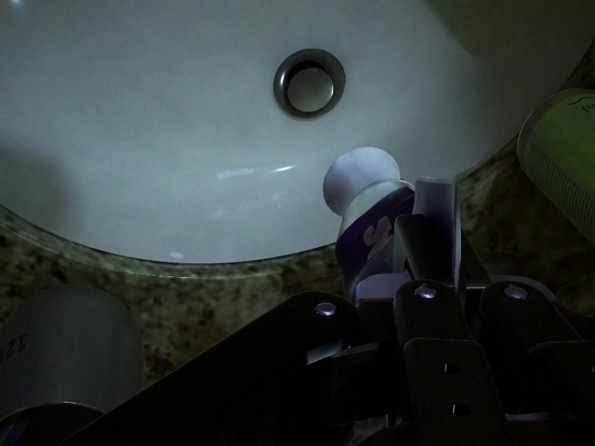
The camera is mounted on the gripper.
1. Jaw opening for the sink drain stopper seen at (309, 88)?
3.7 cm
